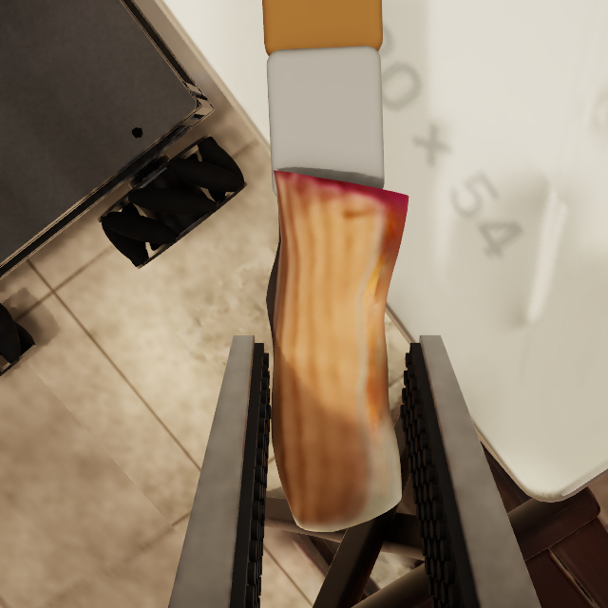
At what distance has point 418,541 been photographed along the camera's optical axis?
74.5 centimetres

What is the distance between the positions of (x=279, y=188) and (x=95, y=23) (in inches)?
22.42

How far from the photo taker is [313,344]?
0.150 m

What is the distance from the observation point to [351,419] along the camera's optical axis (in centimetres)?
15.1

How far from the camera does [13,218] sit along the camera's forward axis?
26.78 inches

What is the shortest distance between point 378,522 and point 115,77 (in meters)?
0.523

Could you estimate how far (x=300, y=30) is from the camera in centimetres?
15.0

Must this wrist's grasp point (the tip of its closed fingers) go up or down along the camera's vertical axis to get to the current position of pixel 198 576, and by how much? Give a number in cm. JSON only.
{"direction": "down", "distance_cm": 2.2}

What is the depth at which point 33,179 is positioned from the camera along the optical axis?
2.205ft

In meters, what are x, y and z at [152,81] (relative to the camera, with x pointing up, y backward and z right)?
(0.202, -0.654, -0.137)

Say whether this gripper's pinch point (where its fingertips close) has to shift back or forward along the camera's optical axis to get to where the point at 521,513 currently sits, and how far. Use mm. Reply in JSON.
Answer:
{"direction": "forward", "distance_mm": 481}

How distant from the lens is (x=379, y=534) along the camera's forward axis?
0.775 m

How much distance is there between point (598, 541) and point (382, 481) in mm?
544

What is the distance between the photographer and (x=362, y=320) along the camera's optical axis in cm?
14.7

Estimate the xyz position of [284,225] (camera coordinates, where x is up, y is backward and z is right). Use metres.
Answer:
(0.016, -0.152, -0.004)

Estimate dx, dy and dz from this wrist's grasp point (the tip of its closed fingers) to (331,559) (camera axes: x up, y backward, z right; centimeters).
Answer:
(-32.7, -81.8, 3.0)

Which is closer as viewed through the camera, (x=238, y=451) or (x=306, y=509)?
(x=238, y=451)

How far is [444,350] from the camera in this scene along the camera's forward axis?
5.78 inches

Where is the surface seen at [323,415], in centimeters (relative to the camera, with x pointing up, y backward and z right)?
(-2.3, -15.1, 0.4)

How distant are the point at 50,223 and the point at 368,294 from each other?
0.601 meters

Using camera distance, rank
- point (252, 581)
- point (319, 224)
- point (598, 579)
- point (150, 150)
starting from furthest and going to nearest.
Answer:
point (150, 150), point (598, 579), point (319, 224), point (252, 581)

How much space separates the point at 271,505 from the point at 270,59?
3.135 ft

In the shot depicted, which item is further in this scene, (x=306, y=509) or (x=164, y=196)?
(x=164, y=196)

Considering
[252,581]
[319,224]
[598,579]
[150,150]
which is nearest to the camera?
[252,581]

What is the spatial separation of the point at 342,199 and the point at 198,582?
77 mm

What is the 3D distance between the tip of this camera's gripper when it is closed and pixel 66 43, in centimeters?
59.1

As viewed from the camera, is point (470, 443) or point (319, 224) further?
point (319, 224)
